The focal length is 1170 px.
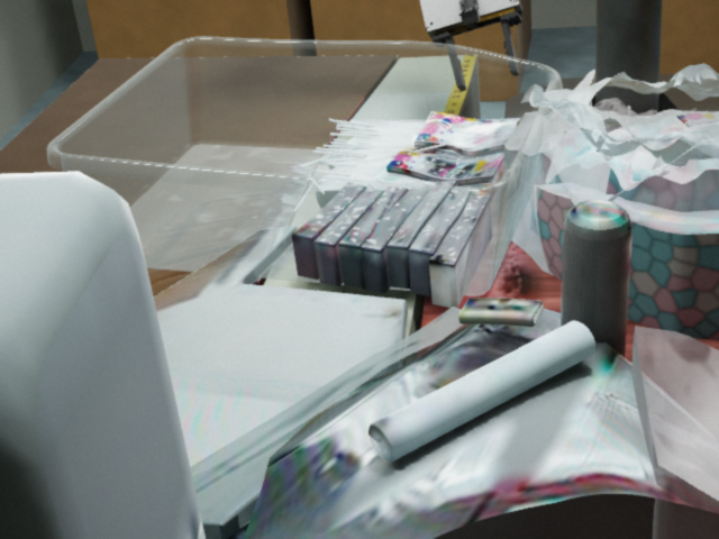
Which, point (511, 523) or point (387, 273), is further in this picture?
point (387, 273)

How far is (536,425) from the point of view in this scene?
103.1 centimetres

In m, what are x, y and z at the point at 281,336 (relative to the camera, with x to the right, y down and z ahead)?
(-0.087, 0.075, 1.312)

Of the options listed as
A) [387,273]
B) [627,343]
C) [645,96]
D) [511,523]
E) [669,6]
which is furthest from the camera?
[669,6]

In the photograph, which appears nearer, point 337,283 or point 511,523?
point 511,523

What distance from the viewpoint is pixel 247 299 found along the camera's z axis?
54.83 inches

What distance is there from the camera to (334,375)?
1.24 meters

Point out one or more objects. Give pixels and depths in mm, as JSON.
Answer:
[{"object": "dark grey bottle", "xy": [608, 273], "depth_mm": 1118}]

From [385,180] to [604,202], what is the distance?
0.48m

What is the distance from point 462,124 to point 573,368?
2.012ft

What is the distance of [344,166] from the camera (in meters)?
1.63

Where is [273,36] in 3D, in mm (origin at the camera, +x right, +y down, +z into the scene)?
(-257, -696, 3498)

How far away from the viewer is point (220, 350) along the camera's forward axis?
1298 mm

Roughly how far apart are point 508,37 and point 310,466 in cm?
88.7

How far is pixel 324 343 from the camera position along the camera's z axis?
1.29 metres

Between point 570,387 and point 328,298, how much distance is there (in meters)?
0.38

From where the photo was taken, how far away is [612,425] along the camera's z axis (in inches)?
40.33

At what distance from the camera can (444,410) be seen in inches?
40.58
